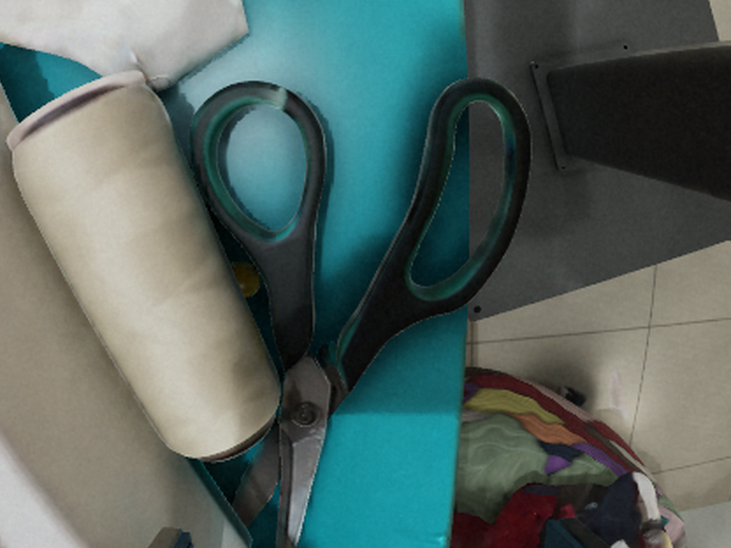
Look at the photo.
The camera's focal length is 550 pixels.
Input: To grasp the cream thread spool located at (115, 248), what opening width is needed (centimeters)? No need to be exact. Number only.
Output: 5
